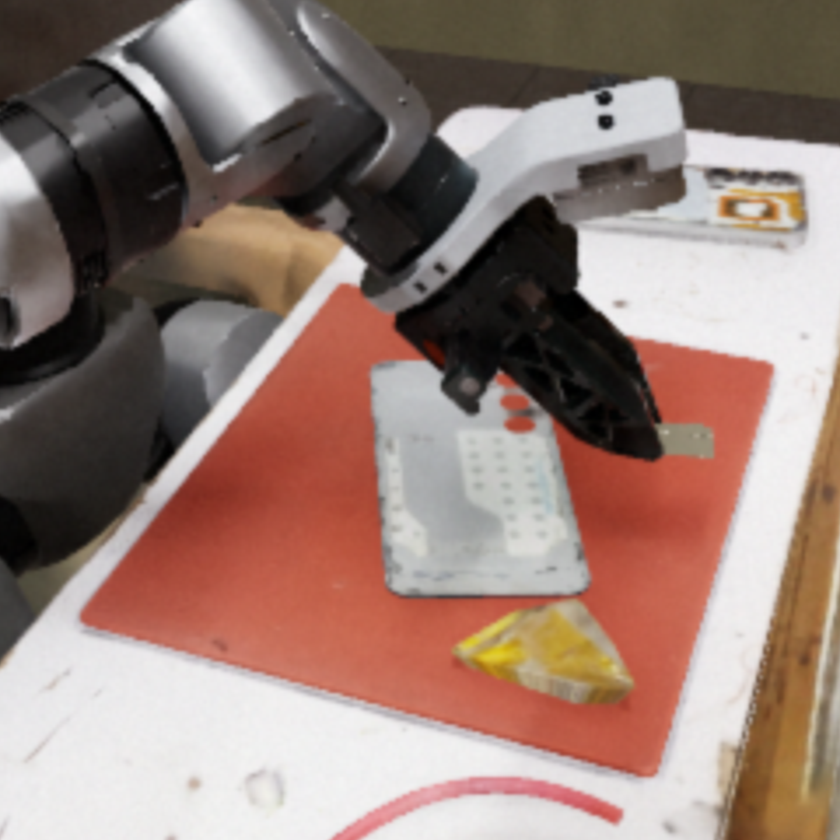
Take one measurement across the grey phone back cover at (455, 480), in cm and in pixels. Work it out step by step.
Physical size ≈ 7.2 cm
Endpoints: (378, 486), (562, 473)
Apparent size = sqrt((562 - 378)^2 + (486 - 473)^2) = 184 px
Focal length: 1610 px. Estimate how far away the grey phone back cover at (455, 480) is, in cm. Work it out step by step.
Distance from the camera = focal length * physical size / apparent size = 1610 * 7.2 / 184 = 63.0 cm
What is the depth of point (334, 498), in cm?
62.4
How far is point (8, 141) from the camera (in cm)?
43.7
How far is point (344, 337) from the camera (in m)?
0.730
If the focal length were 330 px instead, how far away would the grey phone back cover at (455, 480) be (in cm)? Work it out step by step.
Distance from the camera = focal length * physical size / apparent size = 330 * 7.2 / 184 = 12.9 cm
